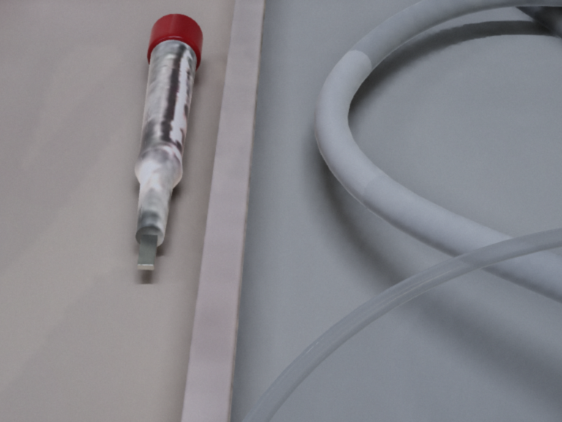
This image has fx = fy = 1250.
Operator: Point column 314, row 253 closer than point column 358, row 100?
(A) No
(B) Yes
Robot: B
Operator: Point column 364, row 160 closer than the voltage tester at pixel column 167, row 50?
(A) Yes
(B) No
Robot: A
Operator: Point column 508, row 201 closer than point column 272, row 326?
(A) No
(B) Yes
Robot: A
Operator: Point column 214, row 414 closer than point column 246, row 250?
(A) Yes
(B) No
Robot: A
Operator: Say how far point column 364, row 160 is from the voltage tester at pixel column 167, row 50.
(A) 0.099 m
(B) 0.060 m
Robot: B
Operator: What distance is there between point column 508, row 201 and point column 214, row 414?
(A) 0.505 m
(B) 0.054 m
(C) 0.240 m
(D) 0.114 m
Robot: D
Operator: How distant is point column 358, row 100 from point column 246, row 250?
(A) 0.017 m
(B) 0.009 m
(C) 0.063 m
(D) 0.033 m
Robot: C
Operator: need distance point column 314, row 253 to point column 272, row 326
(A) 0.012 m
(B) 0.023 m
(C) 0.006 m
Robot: B
